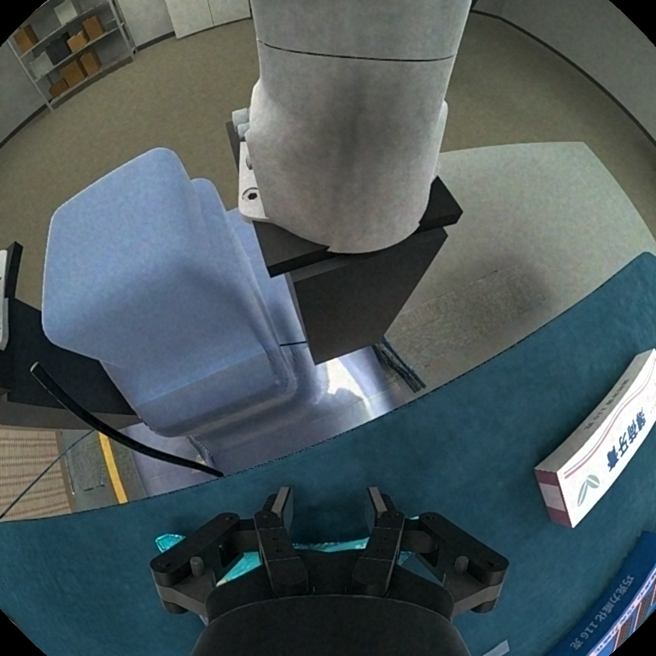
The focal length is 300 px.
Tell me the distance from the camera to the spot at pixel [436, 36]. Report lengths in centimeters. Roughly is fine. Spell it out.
Eight centimetres.

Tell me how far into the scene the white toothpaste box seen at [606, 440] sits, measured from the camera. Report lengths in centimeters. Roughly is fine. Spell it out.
Fifteen centimetres.

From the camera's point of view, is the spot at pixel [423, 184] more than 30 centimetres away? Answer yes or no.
No.

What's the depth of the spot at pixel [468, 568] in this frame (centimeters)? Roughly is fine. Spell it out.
Eight centimetres.

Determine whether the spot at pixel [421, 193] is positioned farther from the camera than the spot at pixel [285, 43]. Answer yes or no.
Yes.

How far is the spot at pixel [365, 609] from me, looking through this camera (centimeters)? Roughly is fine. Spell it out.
Four centimetres.

